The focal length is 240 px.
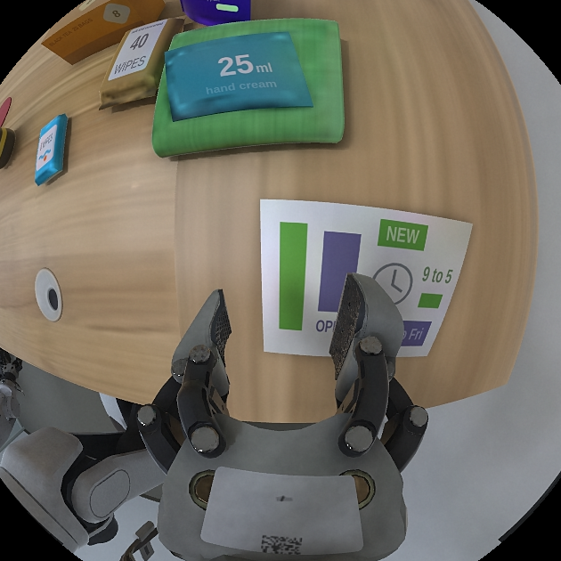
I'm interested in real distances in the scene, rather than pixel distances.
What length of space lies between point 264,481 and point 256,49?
0.261m

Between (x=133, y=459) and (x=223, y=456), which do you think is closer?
(x=223, y=456)

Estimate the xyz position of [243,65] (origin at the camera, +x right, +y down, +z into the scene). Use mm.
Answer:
(-30, -173, 132)

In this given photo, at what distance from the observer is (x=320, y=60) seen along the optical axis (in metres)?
0.135

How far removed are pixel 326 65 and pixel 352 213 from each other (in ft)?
0.439

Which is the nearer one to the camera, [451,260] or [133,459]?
[451,260]

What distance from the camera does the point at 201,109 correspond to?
0.141m

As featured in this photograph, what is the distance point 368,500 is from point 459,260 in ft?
0.729

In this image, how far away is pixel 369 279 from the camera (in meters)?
0.095

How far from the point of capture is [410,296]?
196mm

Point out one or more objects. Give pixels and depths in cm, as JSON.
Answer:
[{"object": "bright blue wipes packet", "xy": [44, 170], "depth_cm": 15.5}, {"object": "light grey disc", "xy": [47, 306], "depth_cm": 20.3}, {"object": "teal sachet", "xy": [231, 65], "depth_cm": 13.2}, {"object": "gold-brown flat packet", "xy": [141, 78], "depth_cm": 13.6}]

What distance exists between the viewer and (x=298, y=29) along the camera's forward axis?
12.6 centimetres

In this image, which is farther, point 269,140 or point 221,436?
point 269,140

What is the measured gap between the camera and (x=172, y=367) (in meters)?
0.082

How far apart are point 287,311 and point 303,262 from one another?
0.143 ft

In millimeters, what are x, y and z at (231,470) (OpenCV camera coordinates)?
(-14, 53, 49)

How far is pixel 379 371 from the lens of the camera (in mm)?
66

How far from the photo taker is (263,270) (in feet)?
0.637
